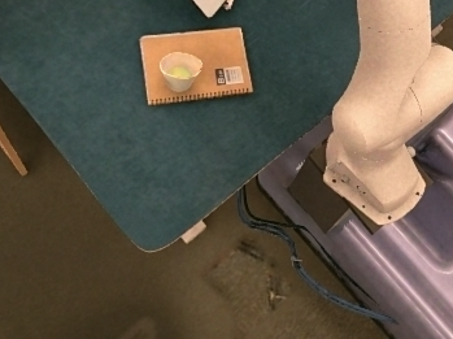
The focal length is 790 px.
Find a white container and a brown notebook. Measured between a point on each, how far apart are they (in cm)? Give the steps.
White container: at (175, 62), depth: about 161.5 cm
Brown notebook: at (221, 59), depth: about 166.7 cm
Difference across the image: about 8.6 cm
Depth difference = 166.7 - 161.5 = 5.2 cm
Distance = sqrt(difference across the image^2 + depth difference^2) = sqrt(8.6^2 + 5.2^2) = 10.0 cm
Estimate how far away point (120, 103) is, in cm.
159.8
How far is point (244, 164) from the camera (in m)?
1.60
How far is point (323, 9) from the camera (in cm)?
177.1
